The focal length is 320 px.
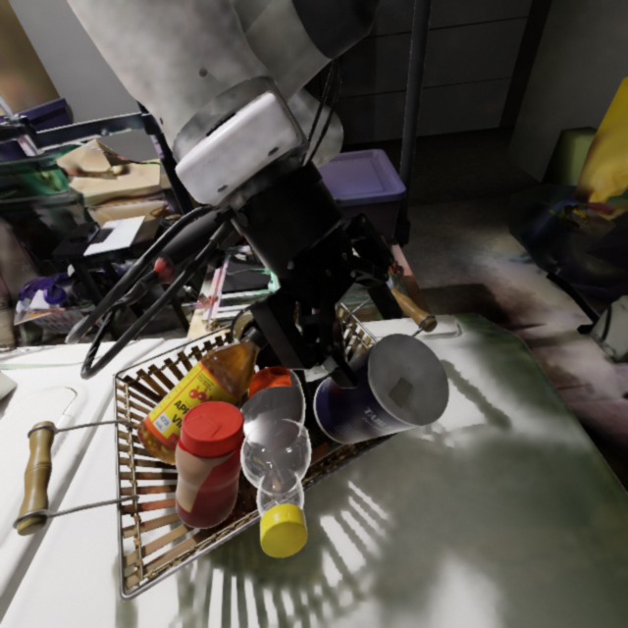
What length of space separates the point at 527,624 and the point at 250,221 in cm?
42.7

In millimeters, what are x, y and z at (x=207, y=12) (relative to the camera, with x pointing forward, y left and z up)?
(178, 59, 168)

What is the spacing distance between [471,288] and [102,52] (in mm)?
2093

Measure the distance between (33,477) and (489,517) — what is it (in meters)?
0.457

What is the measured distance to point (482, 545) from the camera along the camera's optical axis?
1.103 ft

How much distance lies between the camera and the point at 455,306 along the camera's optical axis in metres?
1.875

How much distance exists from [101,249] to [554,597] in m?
1.672

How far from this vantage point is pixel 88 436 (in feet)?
1.573

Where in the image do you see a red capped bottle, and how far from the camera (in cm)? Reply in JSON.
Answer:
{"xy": [196, 485], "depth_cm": 31.0}

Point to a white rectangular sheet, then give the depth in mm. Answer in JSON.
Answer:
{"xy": [106, 237], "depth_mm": 1459}

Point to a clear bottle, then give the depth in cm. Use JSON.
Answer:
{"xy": [274, 476], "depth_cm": 26.9}

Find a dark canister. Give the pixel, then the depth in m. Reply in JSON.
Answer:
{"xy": [382, 398], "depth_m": 0.268}

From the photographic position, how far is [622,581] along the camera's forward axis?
12.04 inches

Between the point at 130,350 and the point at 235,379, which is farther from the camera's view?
the point at 130,350

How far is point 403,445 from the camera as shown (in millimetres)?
419

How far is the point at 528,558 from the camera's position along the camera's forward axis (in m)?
0.325

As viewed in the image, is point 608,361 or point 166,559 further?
point 608,361

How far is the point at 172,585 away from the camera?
337 mm

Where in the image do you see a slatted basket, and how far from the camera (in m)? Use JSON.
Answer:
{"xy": [28, 512], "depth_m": 0.263}

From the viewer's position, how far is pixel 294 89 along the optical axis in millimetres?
274

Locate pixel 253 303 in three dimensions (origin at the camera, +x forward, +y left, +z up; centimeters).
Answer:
(22.8, 4.3, 0.7)

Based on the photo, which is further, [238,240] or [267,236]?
[238,240]
